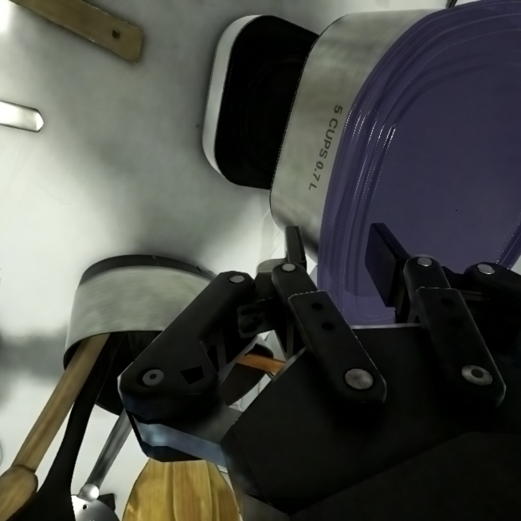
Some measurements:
Compared with the jaws, the wooden spoon @ (197, 482) is off to the left.
Laterally, the spot at (291, 39) lies away from the gripper tips by 0.2 inches to the left.
The separation between the fingertips and the spot at (222, 69) measures 9.3 inches.
Only counting the approach direction, the spot at (201, 290) is forward of the fingertip plane by 6.6 inches.
